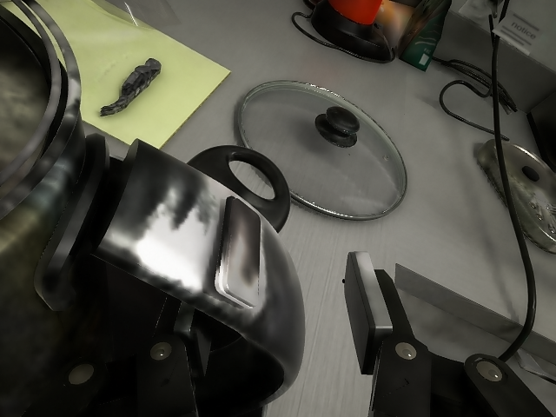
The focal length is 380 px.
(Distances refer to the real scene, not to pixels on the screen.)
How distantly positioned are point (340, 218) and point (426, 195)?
0.584 ft

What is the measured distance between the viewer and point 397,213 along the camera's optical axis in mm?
484

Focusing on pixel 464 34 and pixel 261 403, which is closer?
pixel 261 403

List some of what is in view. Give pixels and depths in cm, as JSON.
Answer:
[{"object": "green package", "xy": [420, 36], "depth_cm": 75.4}, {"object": "black power cable", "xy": [528, 322], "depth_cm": 43.4}]

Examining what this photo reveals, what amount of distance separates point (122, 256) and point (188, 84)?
439 millimetres

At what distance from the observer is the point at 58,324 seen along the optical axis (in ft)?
0.309

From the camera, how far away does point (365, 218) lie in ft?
1.426

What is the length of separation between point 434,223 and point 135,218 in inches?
19.13

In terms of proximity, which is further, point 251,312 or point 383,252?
point 383,252

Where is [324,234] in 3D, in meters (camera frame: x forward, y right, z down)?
(0.413, 0.051, 0.029)

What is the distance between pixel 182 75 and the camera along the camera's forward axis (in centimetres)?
48.1

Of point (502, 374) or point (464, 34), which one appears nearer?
point (502, 374)

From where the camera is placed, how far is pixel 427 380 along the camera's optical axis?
0.090 meters

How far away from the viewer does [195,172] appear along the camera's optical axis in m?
0.100

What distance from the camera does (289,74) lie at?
588 millimetres

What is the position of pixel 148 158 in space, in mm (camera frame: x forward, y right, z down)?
(88, -30, -12)

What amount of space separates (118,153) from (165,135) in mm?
56

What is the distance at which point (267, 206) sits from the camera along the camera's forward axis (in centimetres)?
25.6
